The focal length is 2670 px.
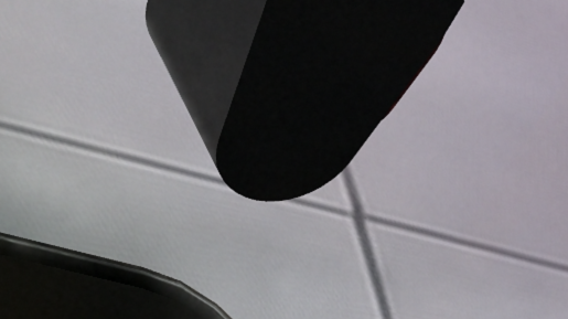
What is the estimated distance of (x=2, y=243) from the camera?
56.9 cm

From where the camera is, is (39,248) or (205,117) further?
(39,248)

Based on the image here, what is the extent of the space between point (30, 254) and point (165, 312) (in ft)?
0.121

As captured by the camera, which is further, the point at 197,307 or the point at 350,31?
the point at 197,307

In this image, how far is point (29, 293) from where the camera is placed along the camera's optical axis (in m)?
0.579

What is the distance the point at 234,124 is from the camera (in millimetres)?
418

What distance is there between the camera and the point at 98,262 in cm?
58.1

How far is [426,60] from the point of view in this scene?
423 millimetres

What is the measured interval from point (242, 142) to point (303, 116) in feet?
0.035

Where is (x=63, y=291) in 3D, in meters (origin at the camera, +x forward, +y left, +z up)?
(0.581, 0.048, -0.029)

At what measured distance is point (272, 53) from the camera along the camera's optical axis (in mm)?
412

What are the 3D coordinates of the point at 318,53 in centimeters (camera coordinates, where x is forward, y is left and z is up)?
(41.5, -0.5, 1.6)

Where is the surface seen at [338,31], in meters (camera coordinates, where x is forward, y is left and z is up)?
(0.413, -0.008, 0.020)

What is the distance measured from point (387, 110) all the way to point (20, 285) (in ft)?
0.557

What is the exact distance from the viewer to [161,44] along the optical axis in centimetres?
44.1

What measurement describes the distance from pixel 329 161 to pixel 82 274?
0.159 meters

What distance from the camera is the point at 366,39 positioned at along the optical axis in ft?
1.366

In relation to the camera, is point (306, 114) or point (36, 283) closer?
point (306, 114)

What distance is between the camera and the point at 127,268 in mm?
585

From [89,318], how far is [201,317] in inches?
0.97
